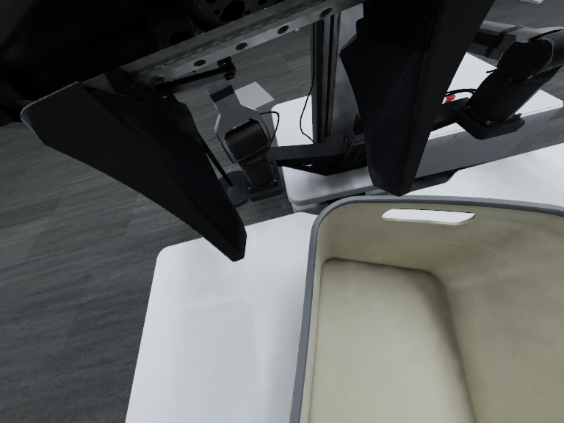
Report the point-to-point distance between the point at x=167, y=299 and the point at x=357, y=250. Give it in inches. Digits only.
16.7
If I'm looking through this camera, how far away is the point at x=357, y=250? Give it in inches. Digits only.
11.8
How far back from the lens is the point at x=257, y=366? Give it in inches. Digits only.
11.7
